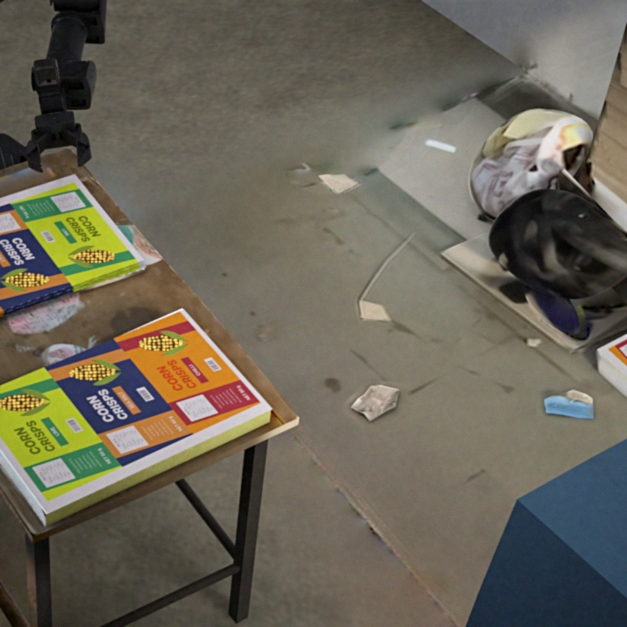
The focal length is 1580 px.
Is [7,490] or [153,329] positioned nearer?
[7,490]

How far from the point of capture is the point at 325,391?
406.7 centimetres

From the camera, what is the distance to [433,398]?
4086mm

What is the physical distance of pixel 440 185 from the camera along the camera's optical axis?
185.50 inches

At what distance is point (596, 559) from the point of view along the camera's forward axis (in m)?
1.836

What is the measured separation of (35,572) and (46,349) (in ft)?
1.435

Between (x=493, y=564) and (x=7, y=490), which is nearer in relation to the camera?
(x=493, y=564)

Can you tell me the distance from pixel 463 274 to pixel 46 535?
76.23 inches

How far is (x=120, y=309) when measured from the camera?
3.198 m

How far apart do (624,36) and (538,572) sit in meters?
2.712

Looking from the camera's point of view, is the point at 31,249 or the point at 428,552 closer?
the point at 31,249

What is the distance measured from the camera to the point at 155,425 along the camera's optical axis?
293.1 centimetres

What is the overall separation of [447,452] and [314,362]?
43.7 centimetres

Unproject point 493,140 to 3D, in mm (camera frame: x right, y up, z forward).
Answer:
(533, 513, 4692)

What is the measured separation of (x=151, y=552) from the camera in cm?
365.1

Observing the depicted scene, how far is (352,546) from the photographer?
3718 millimetres

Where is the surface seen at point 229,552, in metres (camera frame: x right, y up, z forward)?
(-0.183, -0.519, 3.434)
